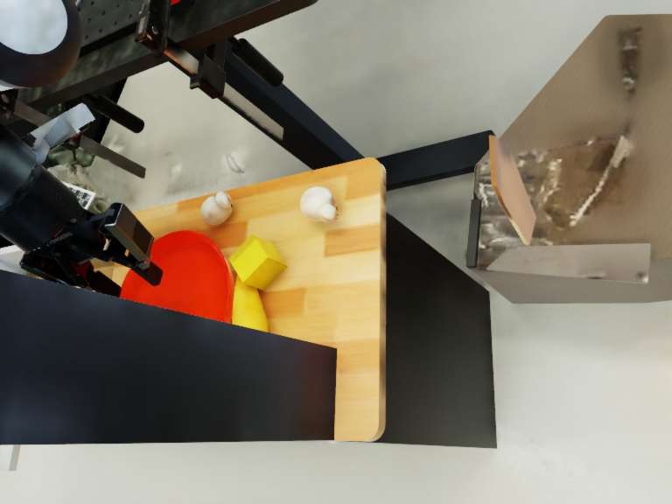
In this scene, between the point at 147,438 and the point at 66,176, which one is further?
the point at 66,176

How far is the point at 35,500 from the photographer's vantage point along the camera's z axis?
1555 millimetres

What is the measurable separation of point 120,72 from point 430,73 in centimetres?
77.6

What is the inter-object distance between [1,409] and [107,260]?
0.329 metres

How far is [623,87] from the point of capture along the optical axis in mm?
841

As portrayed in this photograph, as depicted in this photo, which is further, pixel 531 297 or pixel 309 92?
pixel 309 92

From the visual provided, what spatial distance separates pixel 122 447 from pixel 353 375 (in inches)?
42.60

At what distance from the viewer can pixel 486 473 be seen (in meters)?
1.017

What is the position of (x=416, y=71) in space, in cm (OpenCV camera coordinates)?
(17.7, -39.9, 132.9)

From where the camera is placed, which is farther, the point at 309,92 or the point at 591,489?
the point at 309,92

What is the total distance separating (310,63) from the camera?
1.501 m

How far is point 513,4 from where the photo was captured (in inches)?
49.27

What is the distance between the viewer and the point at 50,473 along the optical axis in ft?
5.100

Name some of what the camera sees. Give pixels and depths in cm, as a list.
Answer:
- yellow block (252, 255): 63.6 cm

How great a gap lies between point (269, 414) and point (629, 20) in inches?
30.03

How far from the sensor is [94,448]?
1499 mm

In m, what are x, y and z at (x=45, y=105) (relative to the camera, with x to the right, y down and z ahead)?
(-0.379, -0.191, 0.783)

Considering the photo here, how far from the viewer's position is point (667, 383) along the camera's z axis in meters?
0.921
